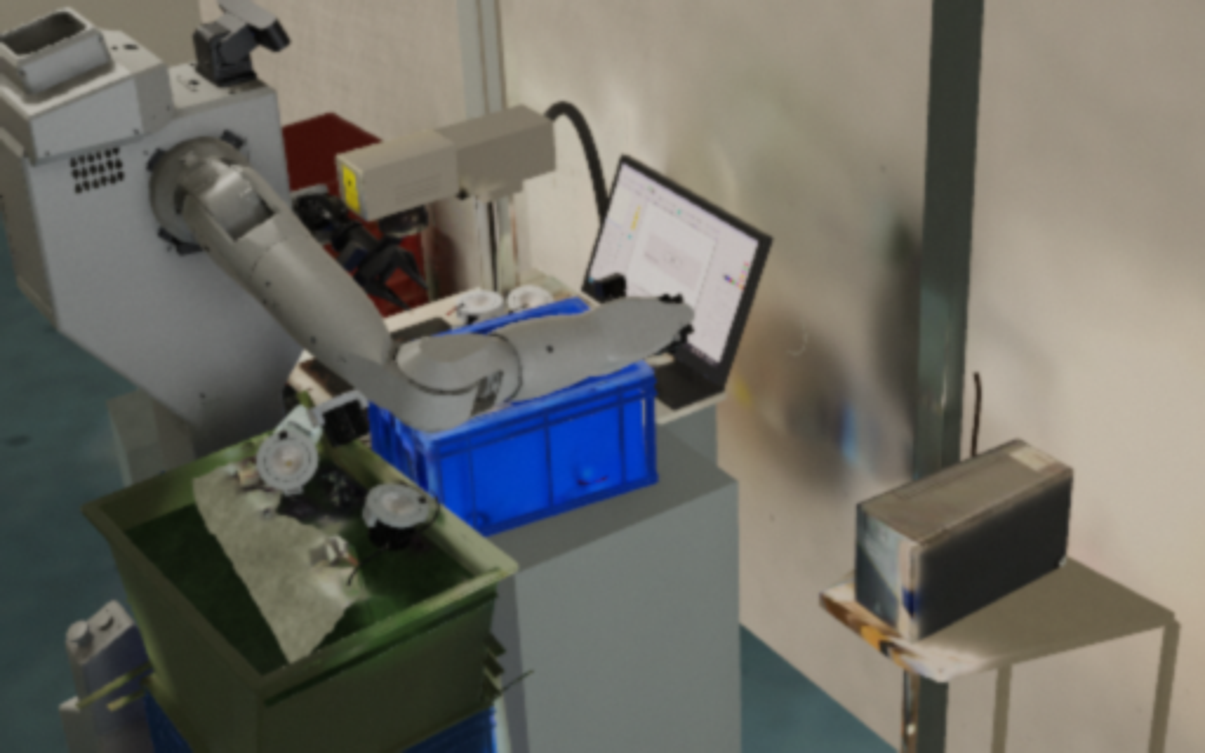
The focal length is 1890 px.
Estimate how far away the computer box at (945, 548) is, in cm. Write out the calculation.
Real size ≈ 36.0 cm
Opposite edges: (854, 586), (1070, 498)
Size in pixels = √((1070 - 854)² + (586 - 498)²) = 233 px
Distance = focal length · real size / size in pixels = 1890 · 36.0 / 233 = 292.0 cm
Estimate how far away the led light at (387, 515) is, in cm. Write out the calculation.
Real size ≈ 7.4 cm
Opposite edges: (365, 508), (416, 524)
Size in pixels = √((416 - 365)² + (524 - 508)²) = 53 px
Distance = focal length · real size / size in pixels = 1890 · 7.4 / 53 = 263.9 cm
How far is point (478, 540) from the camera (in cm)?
257.6
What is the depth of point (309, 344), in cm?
247.7
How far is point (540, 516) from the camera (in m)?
3.029
